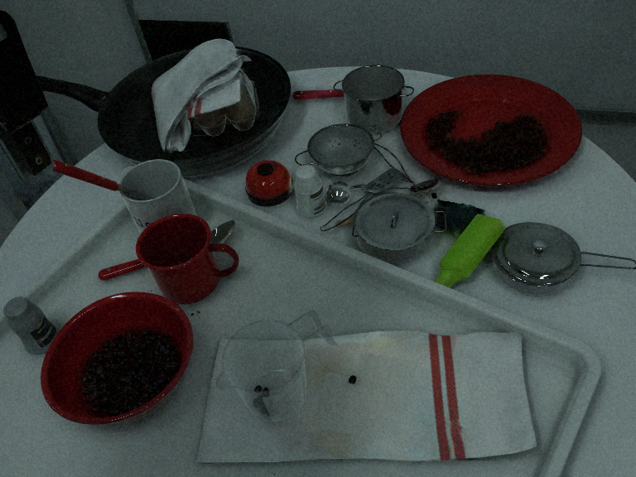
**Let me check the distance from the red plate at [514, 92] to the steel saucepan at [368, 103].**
24.3 centimetres

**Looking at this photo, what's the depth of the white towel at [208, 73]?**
92.5 centimetres

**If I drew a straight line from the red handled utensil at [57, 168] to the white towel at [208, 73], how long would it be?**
31.6 centimetres

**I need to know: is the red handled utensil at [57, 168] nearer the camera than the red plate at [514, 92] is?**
yes

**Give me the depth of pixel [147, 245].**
74.7 centimetres

